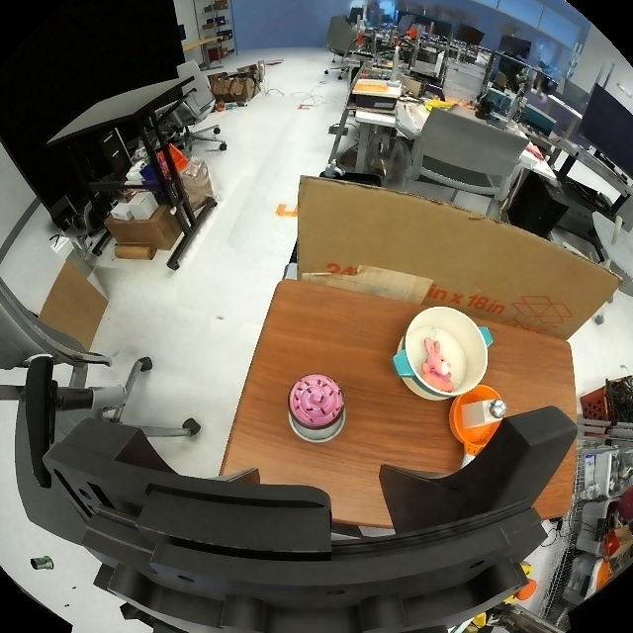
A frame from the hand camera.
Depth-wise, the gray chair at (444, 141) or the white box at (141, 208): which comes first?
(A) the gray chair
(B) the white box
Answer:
A
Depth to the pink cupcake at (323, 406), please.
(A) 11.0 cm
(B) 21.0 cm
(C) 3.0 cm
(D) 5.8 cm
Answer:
B
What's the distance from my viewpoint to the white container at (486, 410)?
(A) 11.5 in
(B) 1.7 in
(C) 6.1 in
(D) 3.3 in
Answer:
A
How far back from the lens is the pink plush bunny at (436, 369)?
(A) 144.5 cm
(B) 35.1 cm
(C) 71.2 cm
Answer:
B
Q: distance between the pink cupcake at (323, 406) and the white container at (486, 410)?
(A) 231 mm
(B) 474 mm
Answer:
A
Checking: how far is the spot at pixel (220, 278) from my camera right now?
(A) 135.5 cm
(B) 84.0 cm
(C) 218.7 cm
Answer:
A
